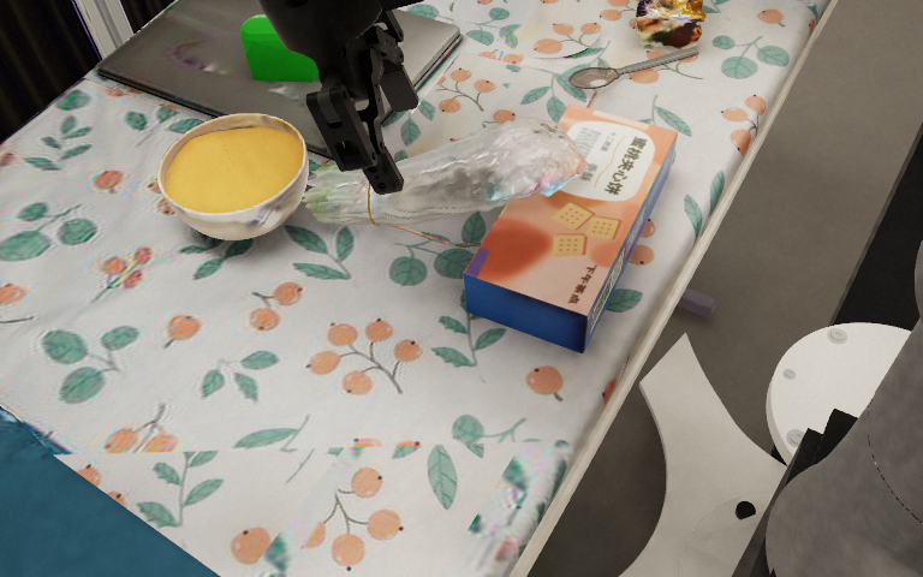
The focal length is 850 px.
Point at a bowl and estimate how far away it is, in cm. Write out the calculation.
Position in the image: (249, 218)
Edge pixels: (163, 195), (307, 159)
Span in pixels = sqrt((307 - 163)^2 + (195 - 159)^2) = 148 px
Real span ≈ 11.8 cm
Depth = focal length * real span / span in pixels = 850 * 11.8 / 148 = 67.8 cm
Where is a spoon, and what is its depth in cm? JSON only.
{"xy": [581, 82], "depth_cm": 79.8}
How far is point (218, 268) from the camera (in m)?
0.680
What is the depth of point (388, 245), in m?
0.685
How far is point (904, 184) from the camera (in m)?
0.813
